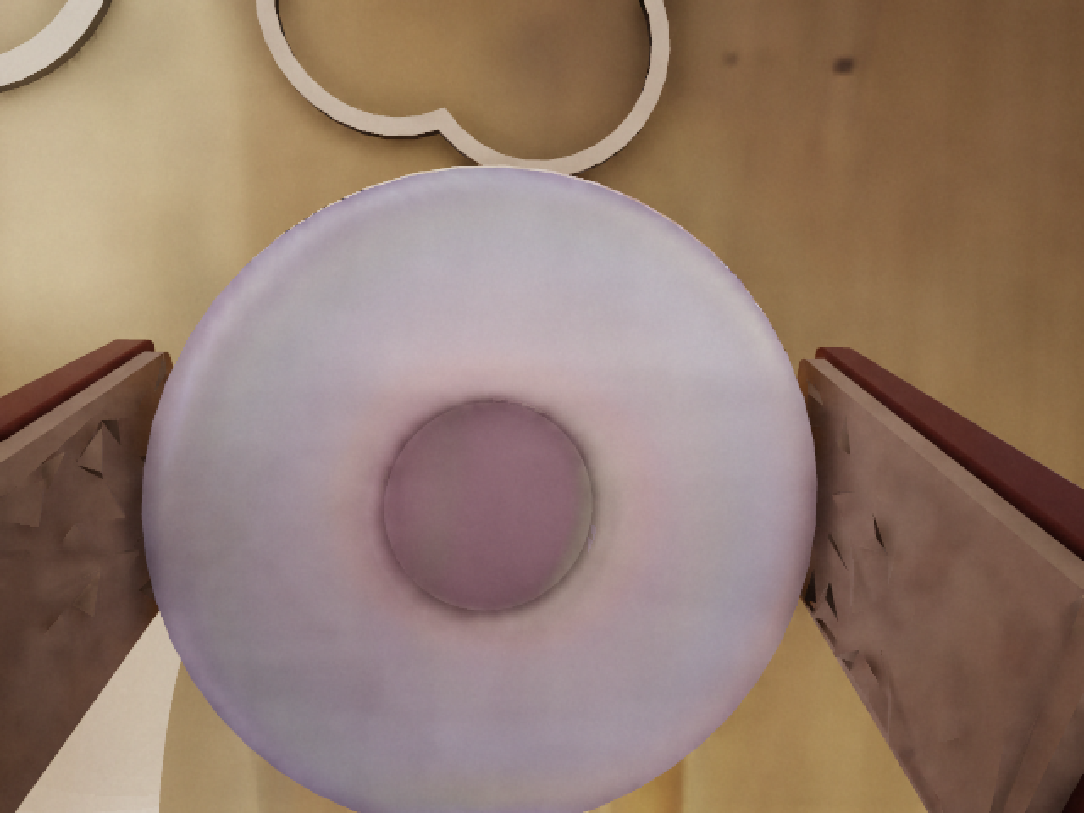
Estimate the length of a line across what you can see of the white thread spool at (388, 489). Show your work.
Physical size: about 5.9 cm
Edge pixels: (142, 489), (815, 489)
Apparent size = 815 - 142 = 673 px
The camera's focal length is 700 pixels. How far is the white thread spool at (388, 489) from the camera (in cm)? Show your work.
Depth = focal length * physical size / apparent size = 700 * 5.9 / 673 = 6.1 cm
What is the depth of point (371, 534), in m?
0.06
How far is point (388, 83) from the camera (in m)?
0.13
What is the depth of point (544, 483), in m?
0.06
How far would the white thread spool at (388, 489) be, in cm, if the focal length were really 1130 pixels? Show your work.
Depth = focal length * physical size / apparent size = 1130 * 5.9 / 673 = 9.9 cm
